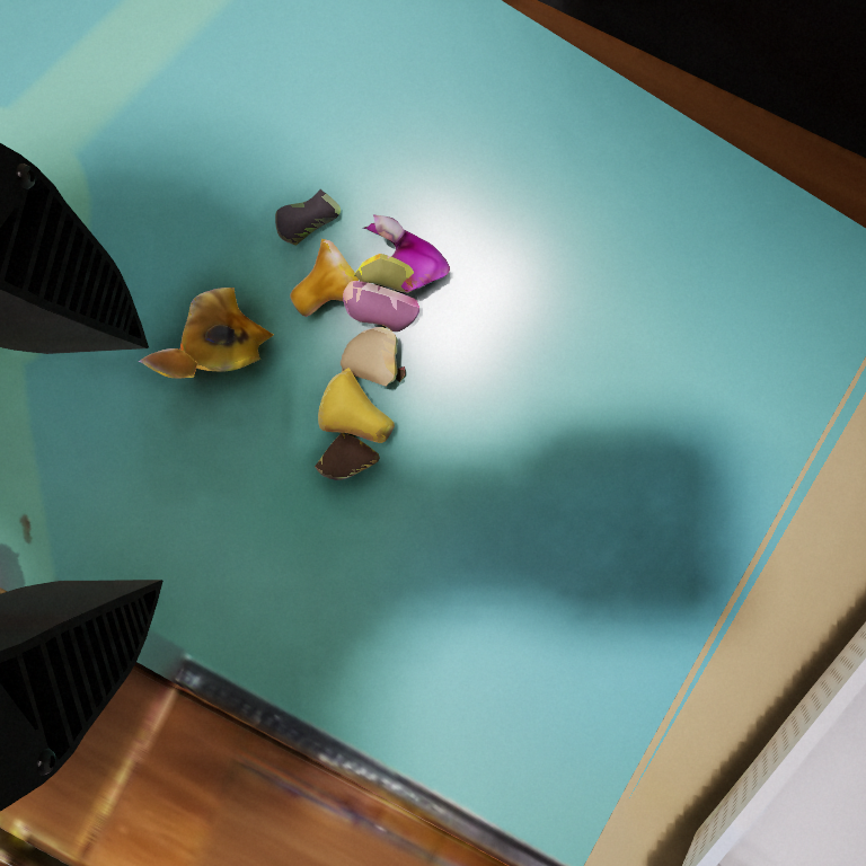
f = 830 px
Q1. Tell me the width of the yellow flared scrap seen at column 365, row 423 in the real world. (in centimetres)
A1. 1.9 centimetres

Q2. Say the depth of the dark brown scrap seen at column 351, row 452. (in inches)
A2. 9.1 inches

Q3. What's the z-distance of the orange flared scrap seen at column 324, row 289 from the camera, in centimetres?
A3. 22.5 centimetres

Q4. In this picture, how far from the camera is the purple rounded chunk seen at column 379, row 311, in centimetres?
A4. 22.5 centimetres

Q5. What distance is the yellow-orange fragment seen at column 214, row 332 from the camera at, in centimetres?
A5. 22.7 centimetres

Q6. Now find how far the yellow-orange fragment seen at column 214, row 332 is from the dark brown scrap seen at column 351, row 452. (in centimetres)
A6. 5.0 centimetres

